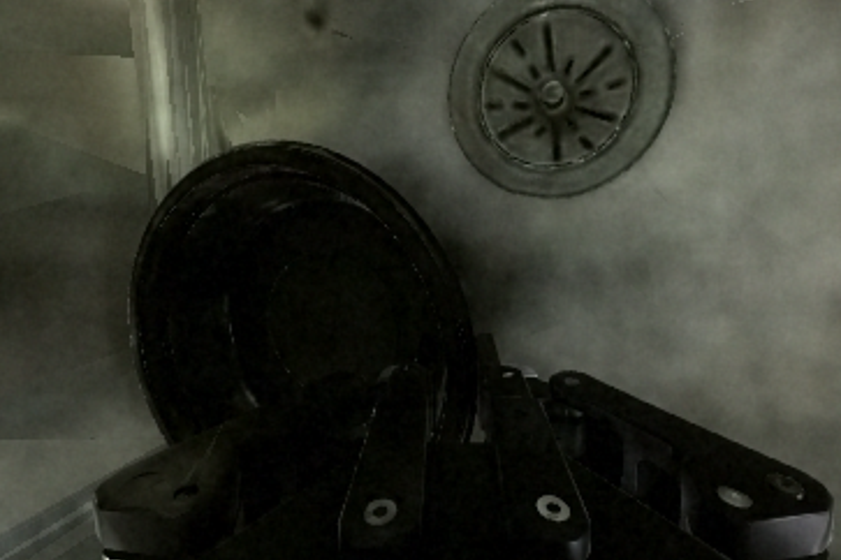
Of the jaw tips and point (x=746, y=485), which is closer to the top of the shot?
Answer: The jaw tips.
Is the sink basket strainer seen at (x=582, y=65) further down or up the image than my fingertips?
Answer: Up.
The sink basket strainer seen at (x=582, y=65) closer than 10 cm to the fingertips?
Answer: No.
